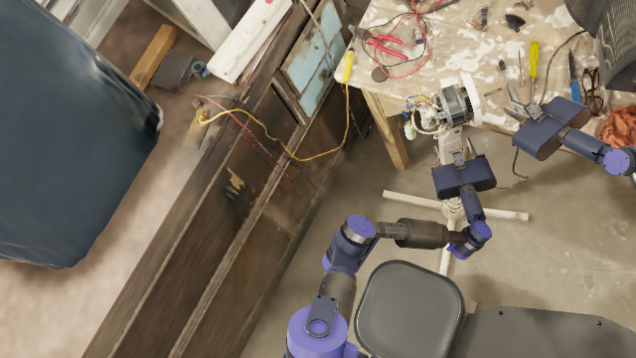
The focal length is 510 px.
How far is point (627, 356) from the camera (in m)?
1.48
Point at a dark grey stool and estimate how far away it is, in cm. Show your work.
Location: (395, 320)
Edge pixels: (361, 297), (460, 335)
Span in pixels = sqrt((460 - 361)^2 + (335 - 297)^2) = 106 px
Real span ≈ 33.1 cm
Depth = focal length * real span / span in pixels = 510 * 33.1 / 106 = 159.3 cm
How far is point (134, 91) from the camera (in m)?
1.40
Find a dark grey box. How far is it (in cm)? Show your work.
Location: (169, 75)
Edge pixels: (163, 91), (185, 52)
Span in pixels = sqrt((185 - 163)^2 + (91 - 52)^2) = 45 px
Real span ≈ 13.5 cm
Depth = focal length * real span / span in pixels = 510 * 13.5 / 45 = 153.0 cm
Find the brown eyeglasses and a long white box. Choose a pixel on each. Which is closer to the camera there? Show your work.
Brown eyeglasses: pixel (595, 106), depth ≈ 130.8 cm
Long white box: pixel (243, 50), depth ≈ 146.6 cm
Compare the depths: 130.8 < 146.6
Closer to the camera: brown eyeglasses
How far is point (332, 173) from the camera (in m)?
2.26
